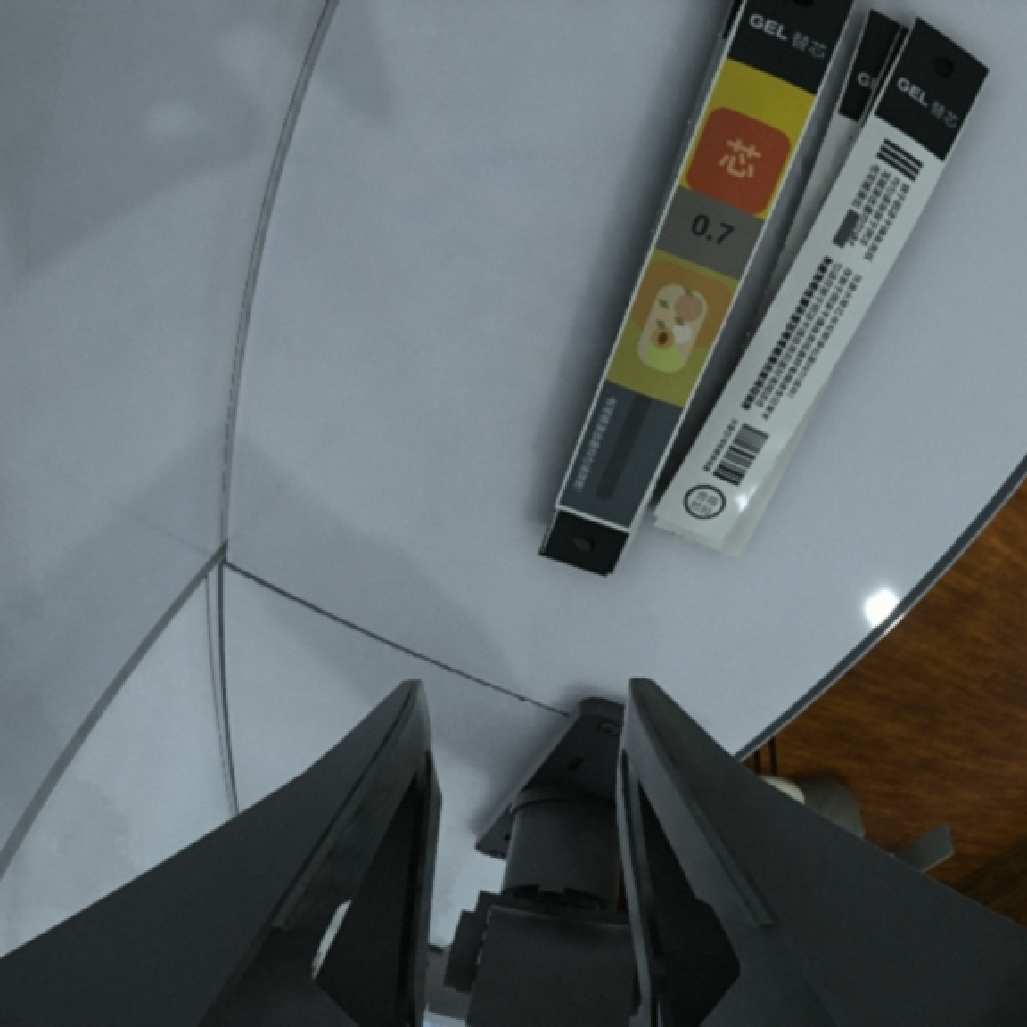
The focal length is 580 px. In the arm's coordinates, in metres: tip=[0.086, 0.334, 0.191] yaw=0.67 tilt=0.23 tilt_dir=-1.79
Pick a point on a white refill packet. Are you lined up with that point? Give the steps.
White refill packet: at (870, 239)
Going straight down, the gripper lands at: (580, 450)
Error right in the image ~ 0.077 m
Error up in the image ~ 0.072 m
Image right, in the arm's axes = (cos(yaw), sin(yaw)) = (cos(0.67), sin(0.67)) = (0.784, 0.621)
Image up, in the arm's axes = (-sin(yaw), cos(yaw)) = (-0.621, 0.784)
Move = error right * image right + error up * image up = 0.077 * (0.784, 0.621) + 0.072 * (-0.621, 0.784) = (0.016, 0.104) m
New position = tip + move = (0.086, 0.334) + (0.016, 0.104) = (0.102, 0.438) m
Length of the move = sqrt(0.016**2 + 0.104**2) = 0.105 m
Lined up (within 0.02 m)? 0.105 >= 0.02, so no
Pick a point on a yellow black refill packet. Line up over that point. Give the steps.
Yellow black refill packet: at (626, 405)
Going straight down, the gripper lands at: (580, 450)
Error right in the image ~ 0.013 m
Error up in the image ~ 0.016 m
Image right, in the arm's axes = (cos(yaw), sin(yaw)) = (cos(0.67), sin(0.67)) = (0.784, 0.621)
Image up, in the arm's axes = (-sin(yaw), cos(yaw)) = (-0.621, 0.784)
Move = error right * image right + error up * image up = 0.013 * (0.784, 0.621) + 0.016 * (-0.621, 0.784) = (0.000, 0.021) m
New position = tip + move = (0.086, 0.334) + (0.000, 0.021) = (0.086, 0.355) m
Length of the move = sqrt(0.000**2 + 0.021**2) = 0.021 m
Lined up already (within 0.02 m)? 0.021 >= 0.02, so no
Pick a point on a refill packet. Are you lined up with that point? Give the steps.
Refill packet: at (879, 49)
Going straight down, the gripper lands at: (580, 450)
Error right in the image ~ 0.076 m
Error up in the image ~ 0.128 m
Image right, in the arm's axes = (cos(yaw), sin(yaw)) = (cos(0.67), sin(0.67)) = (0.784, 0.621)
Image up, in the arm's axes = (-sin(yaw), cos(yaw)) = (-0.621, 0.784)
Move = error right * image right + error up * image up = 0.076 * (0.784, 0.621) + 0.128 * (-0.621, 0.784) = (-0.020, 0.148) m
New position = tip + move = (0.086, 0.334) + (-0.020, 0.148) = (0.066, 0.482) m
Length of the move = sqrt((-0.020)**2 + 0.148**2) = 0.149 m
Lined up (within 0.02 m)? 0.149 >= 0.02, so no
